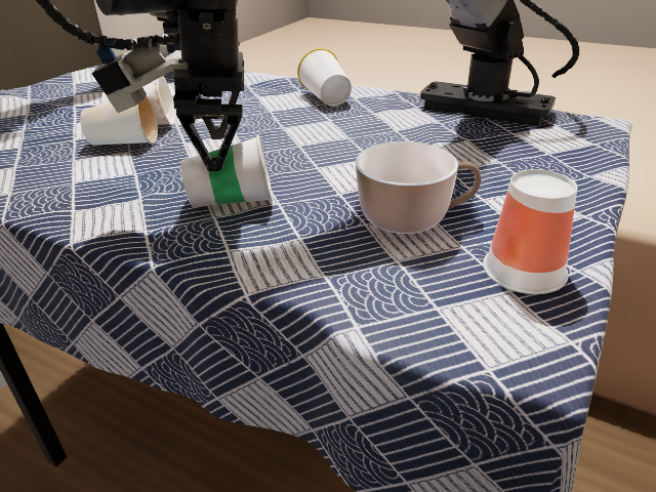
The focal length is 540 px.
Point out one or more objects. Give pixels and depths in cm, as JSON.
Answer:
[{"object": "white paper cup", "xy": [213, 190], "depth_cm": 59.6}, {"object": "ceramic mug", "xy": [384, 171], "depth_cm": 61.1}, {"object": "red paper cup", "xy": [521, 250], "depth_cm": 46.9}]

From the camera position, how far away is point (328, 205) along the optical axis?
62.6 cm

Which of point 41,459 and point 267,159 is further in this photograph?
point 41,459

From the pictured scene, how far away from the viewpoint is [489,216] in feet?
1.953

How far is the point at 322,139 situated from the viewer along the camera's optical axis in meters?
0.785

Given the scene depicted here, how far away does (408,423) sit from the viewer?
0.436 meters

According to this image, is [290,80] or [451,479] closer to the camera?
[451,479]

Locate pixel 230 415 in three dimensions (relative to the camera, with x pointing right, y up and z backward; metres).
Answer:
(-0.106, -0.183, -0.582)

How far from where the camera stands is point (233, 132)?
54.3cm

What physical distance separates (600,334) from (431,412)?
0.490 feet

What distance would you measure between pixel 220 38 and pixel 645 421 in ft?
4.184

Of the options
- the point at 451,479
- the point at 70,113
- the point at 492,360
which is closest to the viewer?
the point at 492,360

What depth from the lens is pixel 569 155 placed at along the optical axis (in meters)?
0.720

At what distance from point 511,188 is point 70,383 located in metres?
1.312

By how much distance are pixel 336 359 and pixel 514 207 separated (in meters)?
0.199

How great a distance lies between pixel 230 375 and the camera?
54.5cm

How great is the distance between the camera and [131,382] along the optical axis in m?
1.396

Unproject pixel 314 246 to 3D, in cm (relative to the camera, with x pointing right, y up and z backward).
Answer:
(-1.4, -0.1, -55.6)
